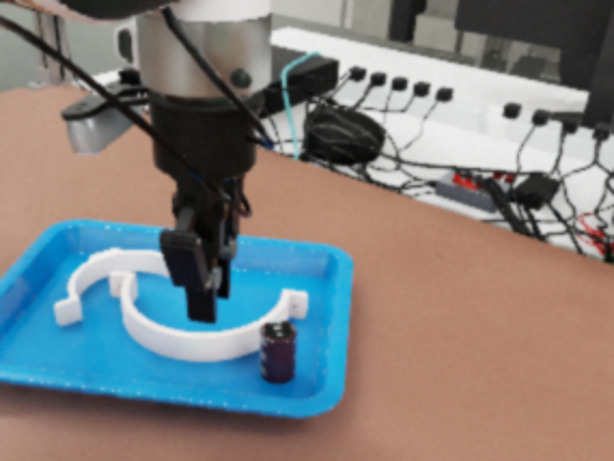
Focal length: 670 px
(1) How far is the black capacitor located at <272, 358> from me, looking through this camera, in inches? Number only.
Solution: 21.9
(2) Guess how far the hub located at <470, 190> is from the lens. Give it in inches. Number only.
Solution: 36.1
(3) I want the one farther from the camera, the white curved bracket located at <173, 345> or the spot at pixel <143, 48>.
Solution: white curved bracket located at <173, 345>
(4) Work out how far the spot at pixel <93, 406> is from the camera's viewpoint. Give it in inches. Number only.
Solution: 21.2
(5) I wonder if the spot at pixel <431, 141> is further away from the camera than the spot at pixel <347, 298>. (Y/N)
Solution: Y
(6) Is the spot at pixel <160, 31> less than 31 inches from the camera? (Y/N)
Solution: Y
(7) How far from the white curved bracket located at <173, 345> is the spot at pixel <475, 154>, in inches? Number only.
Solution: 27.0
